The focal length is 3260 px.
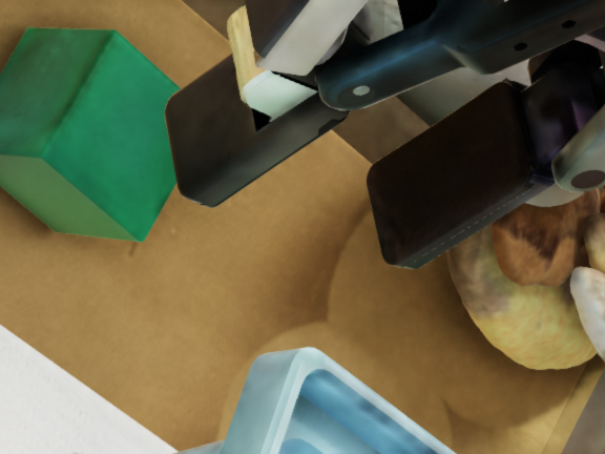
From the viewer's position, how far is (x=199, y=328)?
0.673 metres

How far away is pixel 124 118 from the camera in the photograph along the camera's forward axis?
0.620m

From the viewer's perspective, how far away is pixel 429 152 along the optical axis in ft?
1.978

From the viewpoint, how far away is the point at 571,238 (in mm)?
683

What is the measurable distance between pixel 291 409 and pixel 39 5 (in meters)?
0.336

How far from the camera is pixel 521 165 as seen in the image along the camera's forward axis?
0.585 meters

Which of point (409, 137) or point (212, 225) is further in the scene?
point (409, 137)

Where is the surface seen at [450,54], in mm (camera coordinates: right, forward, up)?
(24, 535, 28)

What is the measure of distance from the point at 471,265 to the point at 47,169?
112 mm

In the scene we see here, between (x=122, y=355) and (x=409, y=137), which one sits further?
(x=409, y=137)

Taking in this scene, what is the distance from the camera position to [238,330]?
26.80 inches

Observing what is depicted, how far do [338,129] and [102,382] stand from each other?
0.088 metres

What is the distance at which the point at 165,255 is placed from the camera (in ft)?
2.186

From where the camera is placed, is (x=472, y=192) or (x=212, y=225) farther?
(x=212, y=225)

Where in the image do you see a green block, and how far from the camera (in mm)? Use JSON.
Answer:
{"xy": [57, 139], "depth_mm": 610}

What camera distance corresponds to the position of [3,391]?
20.09 inches

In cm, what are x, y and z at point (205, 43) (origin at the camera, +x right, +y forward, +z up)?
(-2.0, 66.8, 3.8)

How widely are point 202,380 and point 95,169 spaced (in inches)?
2.93
